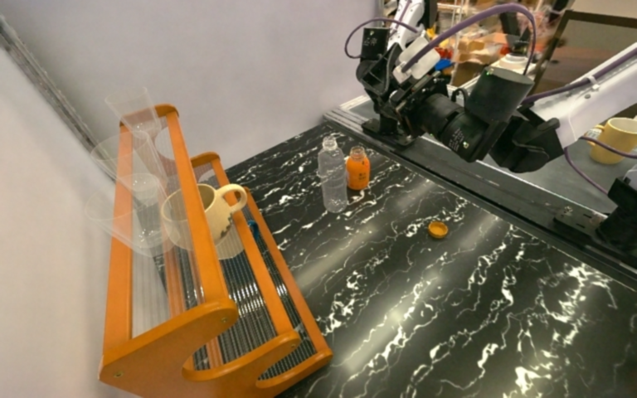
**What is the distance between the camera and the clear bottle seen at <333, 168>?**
Roughly 60.3 centimetres.

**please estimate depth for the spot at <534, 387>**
Roughly 41.1 centimetres.

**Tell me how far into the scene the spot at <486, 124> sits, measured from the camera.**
Roughly 35.2 centimetres.

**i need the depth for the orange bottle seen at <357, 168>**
Roughly 71.0 centimetres.

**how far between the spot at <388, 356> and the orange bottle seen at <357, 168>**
Roughly 43.2 centimetres.

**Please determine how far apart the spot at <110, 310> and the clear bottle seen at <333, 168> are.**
Roughly 45.5 centimetres.

